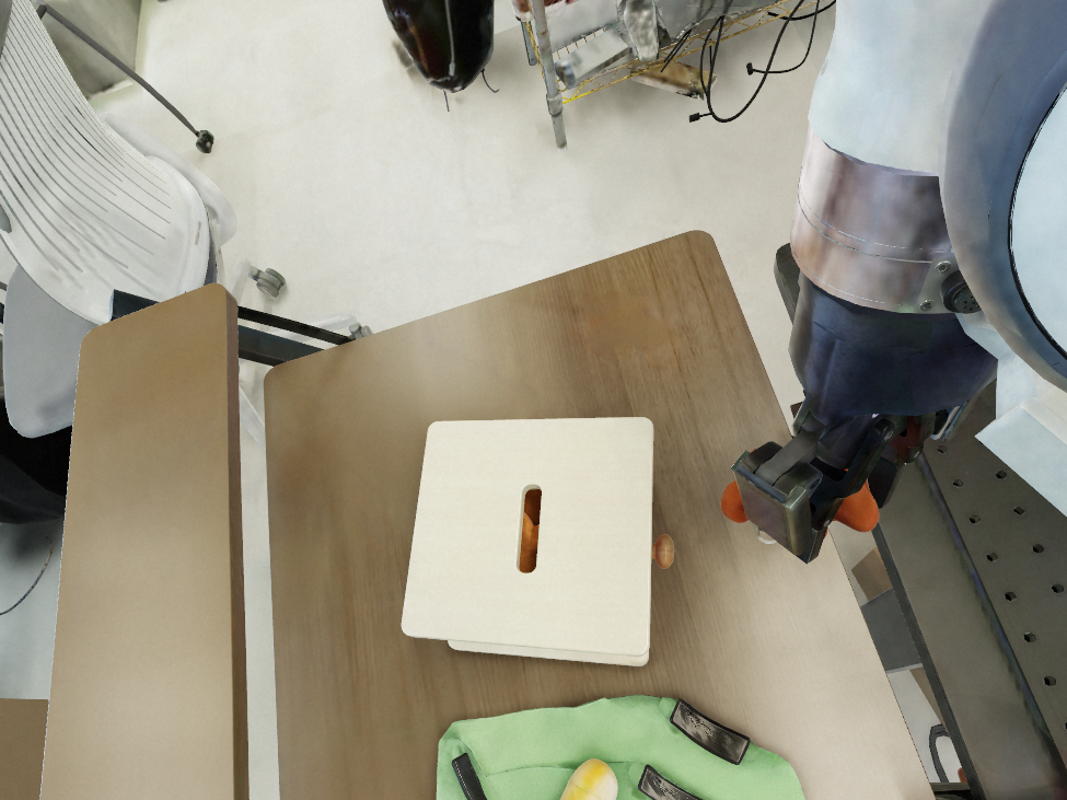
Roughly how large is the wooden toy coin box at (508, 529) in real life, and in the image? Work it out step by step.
True span: about 17.1 cm
Edge pixels: (414, 521), (674, 544)
Apparent span = sqrt((674 - 414)^2 + (544 - 521)^2) = 261 px
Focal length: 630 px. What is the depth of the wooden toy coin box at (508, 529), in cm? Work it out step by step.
Distance from the camera = focal length * true span / apparent span = 630 * 17.1 / 261 = 41.3 cm
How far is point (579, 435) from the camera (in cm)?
40.5
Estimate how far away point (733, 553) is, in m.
0.460
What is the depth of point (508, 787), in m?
0.448
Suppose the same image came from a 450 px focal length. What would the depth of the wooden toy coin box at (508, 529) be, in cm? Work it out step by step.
Distance from the camera = focal length * true span / apparent span = 450 * 17.1 / 261 = 29.5 cm
